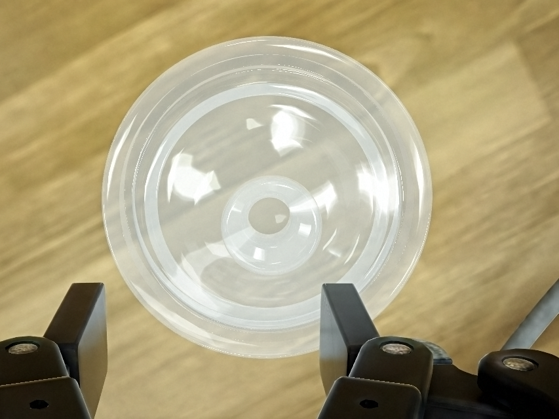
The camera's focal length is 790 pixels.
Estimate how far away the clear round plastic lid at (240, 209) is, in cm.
22.3
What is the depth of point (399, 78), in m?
0.225
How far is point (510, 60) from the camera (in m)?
0.224
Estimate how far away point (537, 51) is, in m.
0.223
